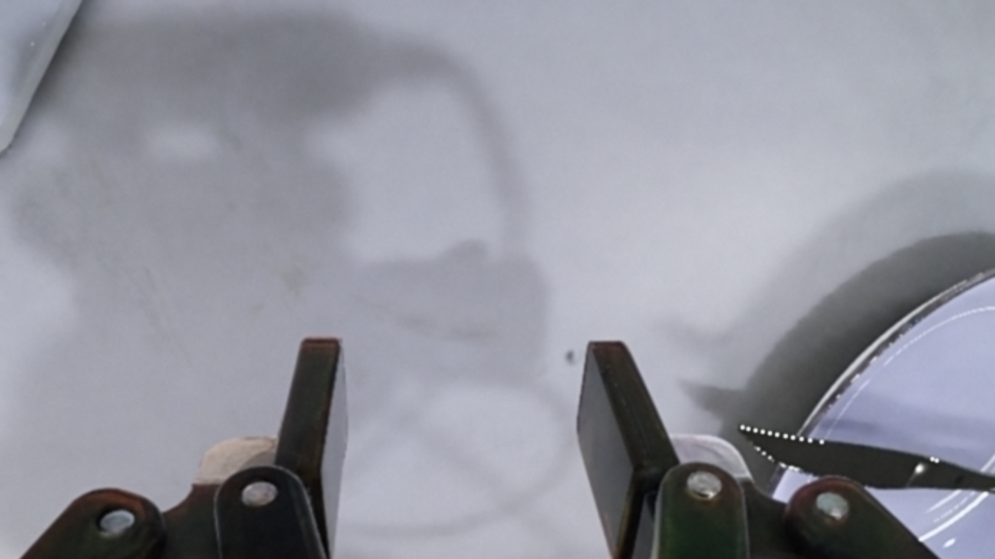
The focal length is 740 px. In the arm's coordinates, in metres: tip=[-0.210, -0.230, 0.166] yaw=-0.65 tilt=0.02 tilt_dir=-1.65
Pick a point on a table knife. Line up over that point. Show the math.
Table knife: pixel (833, 456)
Where the gripper would land: (444, 223)
Error right in the picture ≈ 0.124 m
Error up in the picture ≈ -0.061 m
Picture right, in the arm's axes = (cos(yaw), sin(yaw)) = (cos(-0.65), sin(-0.65)) = (0.796, -0.605)
Picture up, in the arm's axes = (-sin(yaw), cos(yaw)) = (0.605, 0.796)
Move = error right · picture right + error up · picture up = 0.124 · (0.796, -0.605) + (-0.061) · (0.605, 0.796) = (0.062, -0.124) m
Goal = tip + move = (-0.210, -0.230) + (0.062, -0.124) = (-0.148, -0.354) m
Length of the move = √(0.062² + (-0.124)²) = 0.139 m
Lined up before the move (within 0.02 m)? 0.139 ≥ 0.02, so no
